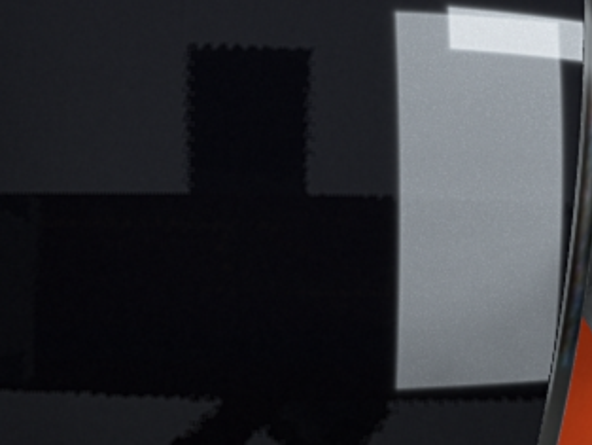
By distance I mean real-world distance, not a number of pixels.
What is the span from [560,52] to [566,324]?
1.15 inches

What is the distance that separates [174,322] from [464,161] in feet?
0.110

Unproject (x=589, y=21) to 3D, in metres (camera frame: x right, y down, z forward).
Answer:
(0.031, -0.021, 0.065)

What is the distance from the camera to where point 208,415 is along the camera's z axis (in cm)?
6.9

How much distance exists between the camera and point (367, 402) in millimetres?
70

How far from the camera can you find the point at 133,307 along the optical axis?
6.7cm

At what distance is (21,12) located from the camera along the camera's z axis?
6.1 cm

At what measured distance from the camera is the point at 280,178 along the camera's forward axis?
0.214ft

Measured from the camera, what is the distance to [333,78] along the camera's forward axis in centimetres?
6.4

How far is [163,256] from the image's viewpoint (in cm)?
6.6

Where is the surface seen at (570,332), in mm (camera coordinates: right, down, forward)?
(31, 12, 70)

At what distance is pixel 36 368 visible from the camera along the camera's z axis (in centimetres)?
6.7

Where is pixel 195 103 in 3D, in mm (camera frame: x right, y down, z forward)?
(-10, -12, 64)

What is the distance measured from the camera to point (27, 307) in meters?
0.066
